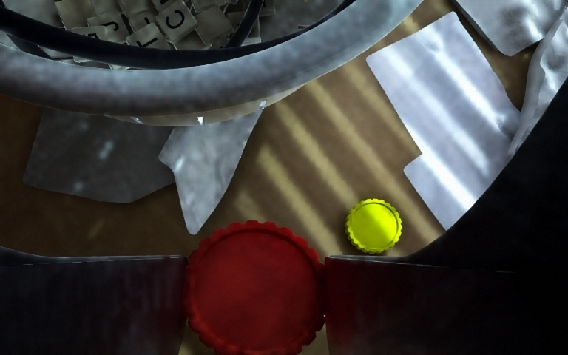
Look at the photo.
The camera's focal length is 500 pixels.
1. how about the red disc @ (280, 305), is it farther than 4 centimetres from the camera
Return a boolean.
True
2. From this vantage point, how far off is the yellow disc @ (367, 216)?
30.2 centimetres.
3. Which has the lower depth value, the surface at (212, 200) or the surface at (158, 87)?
The surface at (158, 87).
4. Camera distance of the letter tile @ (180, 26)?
29.0 centimetres.
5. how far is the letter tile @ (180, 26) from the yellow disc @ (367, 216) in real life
15.7 centimetres.
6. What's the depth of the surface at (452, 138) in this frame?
32.2 centimetres.
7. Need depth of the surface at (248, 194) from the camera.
30.7 centimetres.
